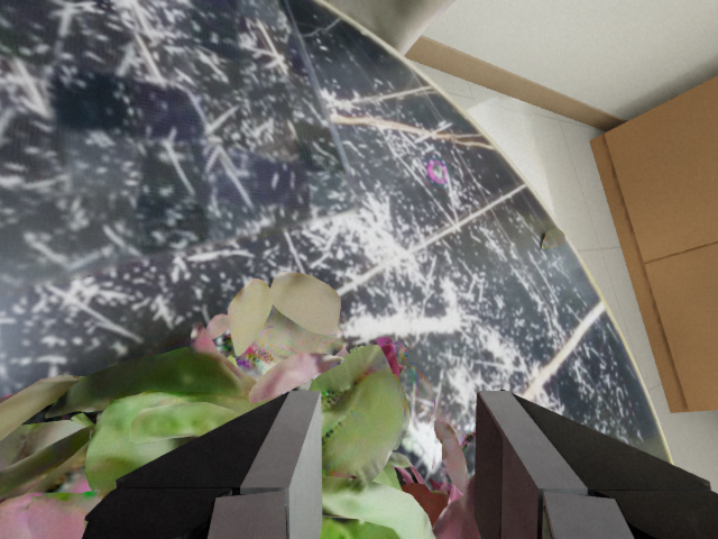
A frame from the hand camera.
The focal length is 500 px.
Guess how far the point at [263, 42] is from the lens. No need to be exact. Around 11 inches.
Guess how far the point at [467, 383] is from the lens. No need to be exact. Around 12 inches.
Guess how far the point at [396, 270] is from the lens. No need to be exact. Around 12 inches.
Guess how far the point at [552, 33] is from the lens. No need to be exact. Around 65 inches.
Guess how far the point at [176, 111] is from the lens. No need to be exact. Around 10 inches.
